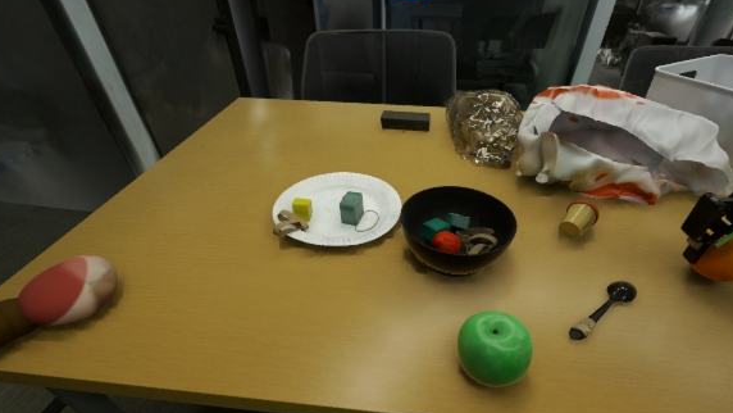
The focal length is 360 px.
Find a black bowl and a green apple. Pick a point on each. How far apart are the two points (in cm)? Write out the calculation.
Black bowl: pixel (479, 208), depth ≈ 58.8 cm
Green apple: pixel (505, 345), depth ≈ 36.0 cm
Offset across the image ≈ 17.0 cm
Depth offset = 58.8 - 36.0 = 22.8 cm
Straight-line distance = √(offset across the image² + depth offset²) = √(17.0² + 22.8²) = 28.4 cm
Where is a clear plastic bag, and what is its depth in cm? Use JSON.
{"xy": [472, 126], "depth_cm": 78.1}
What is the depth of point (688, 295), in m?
0.504
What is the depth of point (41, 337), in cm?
44.2
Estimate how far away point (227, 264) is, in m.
0.542
